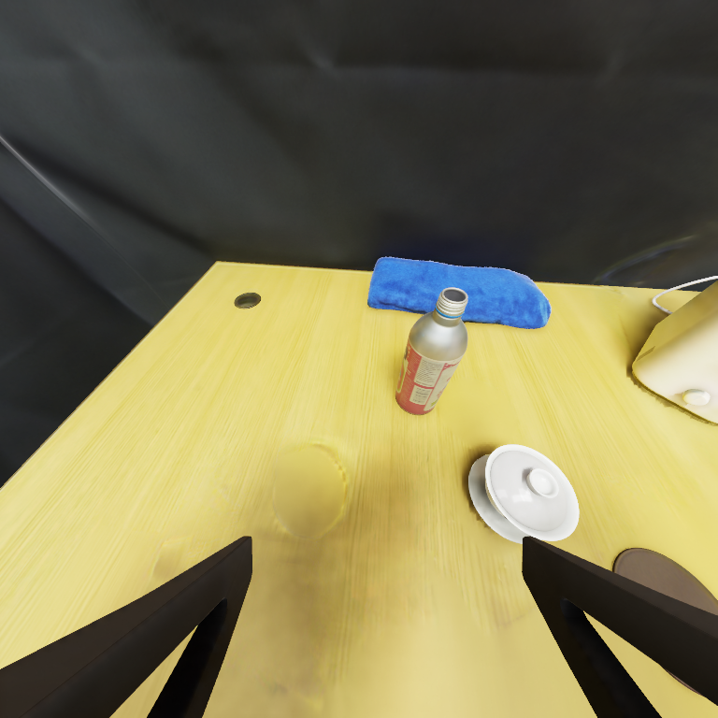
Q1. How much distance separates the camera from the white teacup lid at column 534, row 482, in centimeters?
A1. 22.7 cm

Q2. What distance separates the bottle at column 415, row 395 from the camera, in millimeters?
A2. 312 mm

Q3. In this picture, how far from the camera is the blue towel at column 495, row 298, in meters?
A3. 0.476 m

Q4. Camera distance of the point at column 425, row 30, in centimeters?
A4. 26.8 cm

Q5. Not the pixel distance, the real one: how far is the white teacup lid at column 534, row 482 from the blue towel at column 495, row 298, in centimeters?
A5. 36.6 cm

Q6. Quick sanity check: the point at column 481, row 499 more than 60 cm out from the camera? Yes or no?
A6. No

